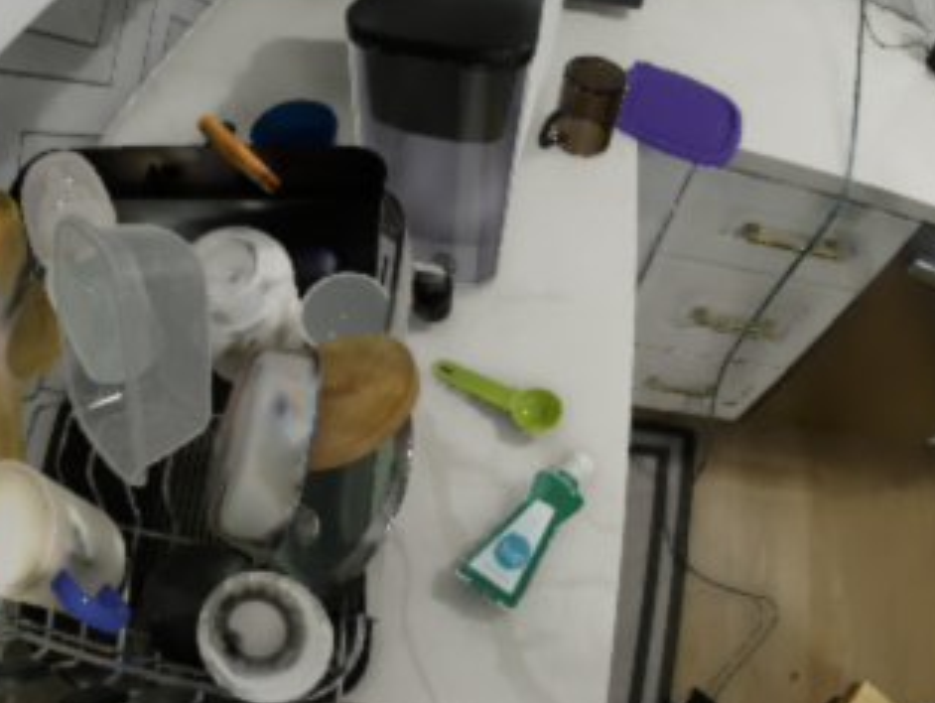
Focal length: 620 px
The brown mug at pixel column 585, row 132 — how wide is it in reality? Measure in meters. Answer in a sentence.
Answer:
Measured across, the brown mug at pixel column 585, row 132 comes to 0.065m.
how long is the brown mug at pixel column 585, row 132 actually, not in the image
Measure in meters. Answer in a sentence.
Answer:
The real-world length of the brown mug at pixel column 585, row 132 comes to approximately 0.114m.
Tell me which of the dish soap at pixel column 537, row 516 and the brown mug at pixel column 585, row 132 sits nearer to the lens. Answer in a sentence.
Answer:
Of the brown mug at pixel column 585, row 132 and the dish soap at pixel column 537, row 516, the one nearer the lens is the dish soap.
